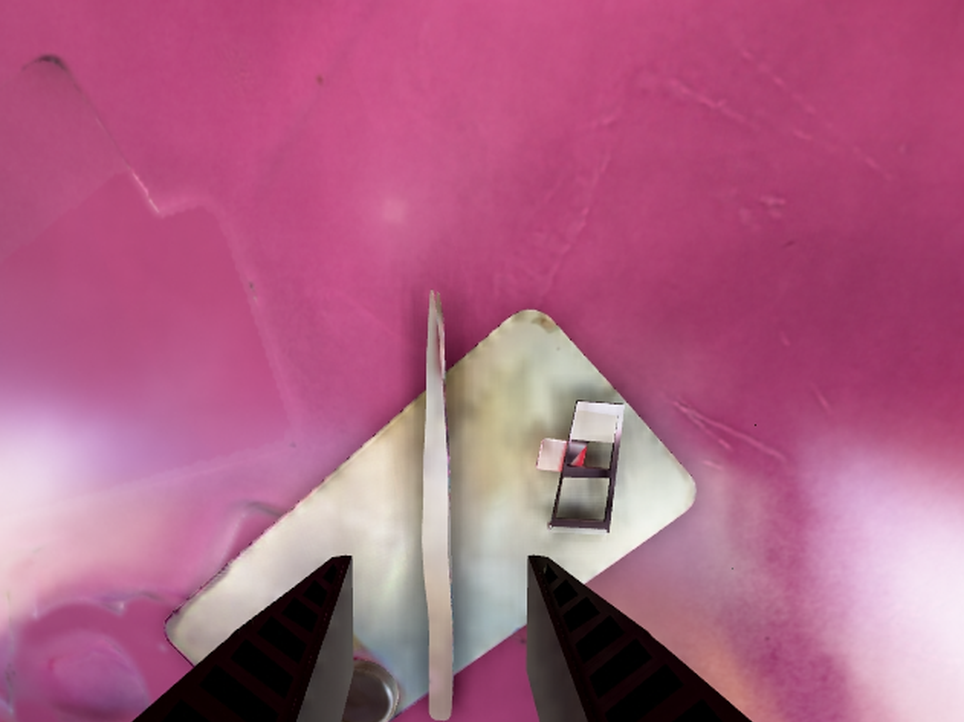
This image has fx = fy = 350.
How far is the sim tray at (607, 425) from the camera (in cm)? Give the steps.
True size: about 2.2 cm
Opposite edges: (536, 461), (617, 471)
Size in the image = sqrt((617 - 536)^2 + (471 - 461)^2) = 82 px
Depth = focal length * true size / size in the image = 350 * 2.2 / 82 = 9.4 cm
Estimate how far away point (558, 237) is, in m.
0.094
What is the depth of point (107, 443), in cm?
11.2
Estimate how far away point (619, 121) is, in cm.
8.9
